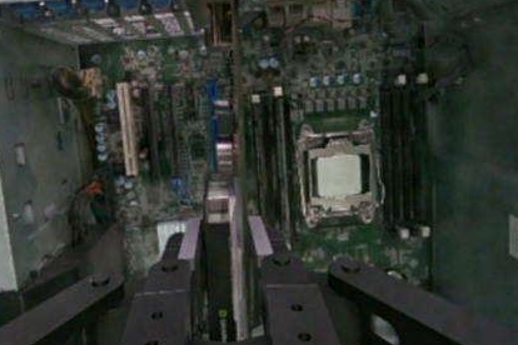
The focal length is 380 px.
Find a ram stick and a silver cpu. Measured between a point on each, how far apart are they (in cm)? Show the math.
Ram stick: pixel (263, 189), depth ≈ 33.8 cm
Silver cpu: pixel (334, 174), depth ≈ 36.4 cm
Gap across the image ≈ 7.2 cm
Depth gap = 36.4 - 33.8 = 2.6 cm
Total distance = √(gap across the image² + depth gap²) = √(7.2² + 2.6²) = 7.7 cm
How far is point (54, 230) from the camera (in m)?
0.278
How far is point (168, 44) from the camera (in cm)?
35.2
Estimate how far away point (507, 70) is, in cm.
26.6
